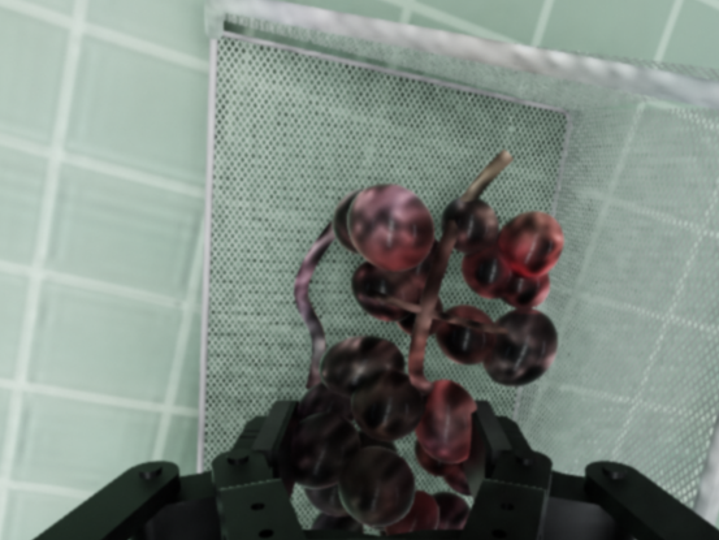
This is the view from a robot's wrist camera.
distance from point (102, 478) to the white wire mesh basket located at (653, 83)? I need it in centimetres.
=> roughly 21.0 cm
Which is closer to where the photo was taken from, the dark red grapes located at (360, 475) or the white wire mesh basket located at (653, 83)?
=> the white wire mesh basket
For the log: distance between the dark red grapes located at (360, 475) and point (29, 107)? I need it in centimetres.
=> roughly 14.7 cm
